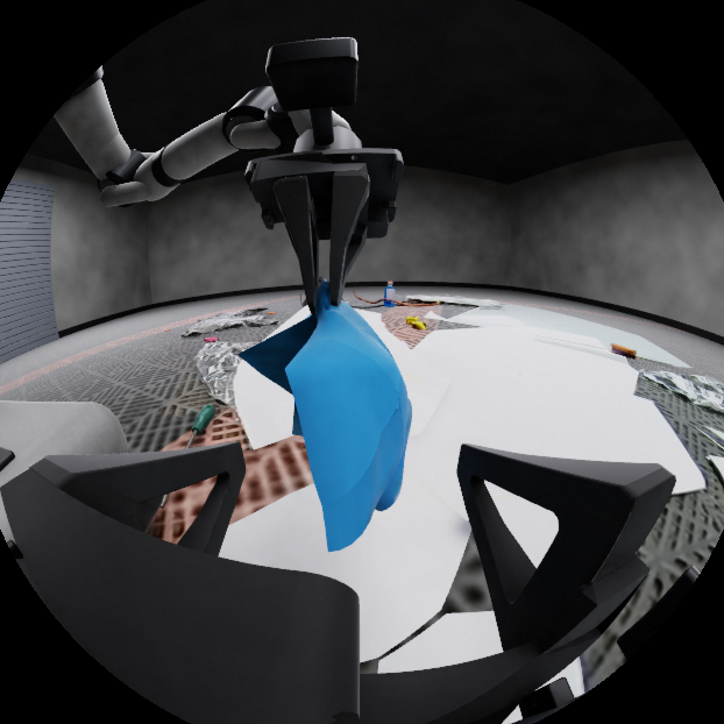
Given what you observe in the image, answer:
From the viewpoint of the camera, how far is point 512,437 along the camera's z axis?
1.392ft

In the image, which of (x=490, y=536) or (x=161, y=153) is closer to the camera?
(x=490, y=536)

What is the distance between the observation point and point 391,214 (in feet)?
0.62

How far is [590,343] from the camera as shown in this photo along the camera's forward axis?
1057 mm

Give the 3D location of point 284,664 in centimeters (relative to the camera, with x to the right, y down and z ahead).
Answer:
(-0.6, 2.3, 1.1)

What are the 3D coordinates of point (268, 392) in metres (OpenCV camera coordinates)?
(-0.216, 0.071, 0.604)

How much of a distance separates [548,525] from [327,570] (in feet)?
0.86

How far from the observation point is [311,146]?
144 millimetres

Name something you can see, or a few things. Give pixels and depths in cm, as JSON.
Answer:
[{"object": "blue cloth scrap", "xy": [341, 367], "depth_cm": 10.7}, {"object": "crumpled silver film", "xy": [654, 376], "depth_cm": 58.4}, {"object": "crumpled clear film", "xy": [215, 364], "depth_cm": 83.2}]

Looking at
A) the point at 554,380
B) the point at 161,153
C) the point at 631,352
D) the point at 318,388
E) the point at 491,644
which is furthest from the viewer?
the point at 631,352

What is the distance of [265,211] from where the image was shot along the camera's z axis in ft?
0.58

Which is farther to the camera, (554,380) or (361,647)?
(554,380)

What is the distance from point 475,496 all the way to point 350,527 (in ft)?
0.15

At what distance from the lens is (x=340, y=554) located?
241 millimetres

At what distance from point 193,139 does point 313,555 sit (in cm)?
48.2

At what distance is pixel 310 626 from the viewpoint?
0.01 m

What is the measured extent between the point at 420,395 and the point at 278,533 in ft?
1.32

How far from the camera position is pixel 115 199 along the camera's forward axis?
234 mm
